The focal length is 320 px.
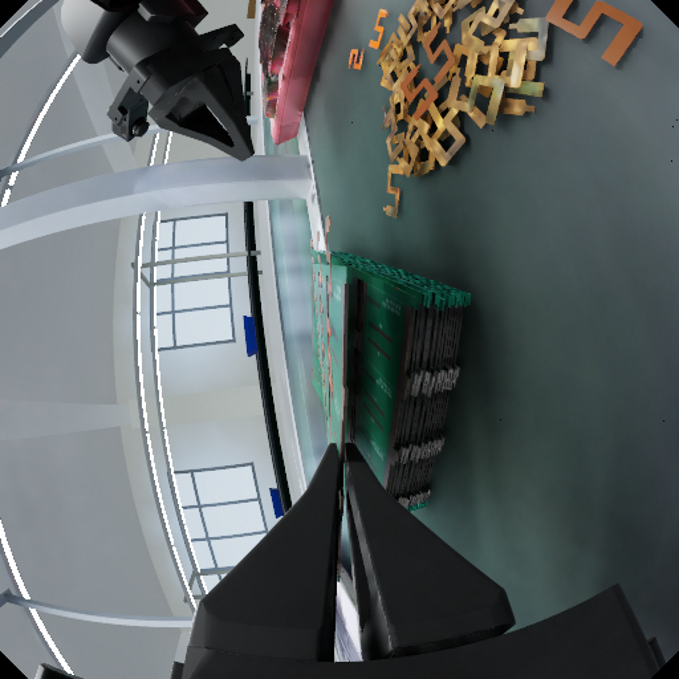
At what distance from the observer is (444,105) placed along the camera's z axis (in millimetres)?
97

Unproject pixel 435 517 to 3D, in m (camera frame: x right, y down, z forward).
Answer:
(0.052, 0.096, 0.147)

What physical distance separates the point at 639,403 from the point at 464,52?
12.6cm

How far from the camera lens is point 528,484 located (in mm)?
87

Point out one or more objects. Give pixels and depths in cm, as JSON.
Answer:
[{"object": "orange flat cable", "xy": [407, 81], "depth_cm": 11.0}, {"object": "grey post", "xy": [165, 177], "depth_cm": 25.8}, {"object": "green circuit board panel", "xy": [332, 283], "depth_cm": 10.3}, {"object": "flat angular strip", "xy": [532, 55], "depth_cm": 5.3}]

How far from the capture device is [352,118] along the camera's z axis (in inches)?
7.46

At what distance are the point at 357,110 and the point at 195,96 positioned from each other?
11.0 centimetres

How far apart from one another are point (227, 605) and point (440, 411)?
11.6 cm

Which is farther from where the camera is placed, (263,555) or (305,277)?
(305,277)

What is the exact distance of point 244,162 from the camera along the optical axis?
0.930 ft

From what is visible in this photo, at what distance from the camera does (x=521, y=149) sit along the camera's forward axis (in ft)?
0.241

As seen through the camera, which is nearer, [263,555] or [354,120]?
[263,555]

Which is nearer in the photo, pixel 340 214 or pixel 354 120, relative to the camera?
pixel 354 120

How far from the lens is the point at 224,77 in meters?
0.151

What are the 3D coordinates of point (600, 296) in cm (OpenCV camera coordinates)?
(6.5, -1.1, 6.0)

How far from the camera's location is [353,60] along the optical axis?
0.552ft

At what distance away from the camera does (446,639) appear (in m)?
0.027

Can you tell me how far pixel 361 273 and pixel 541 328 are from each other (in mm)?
85
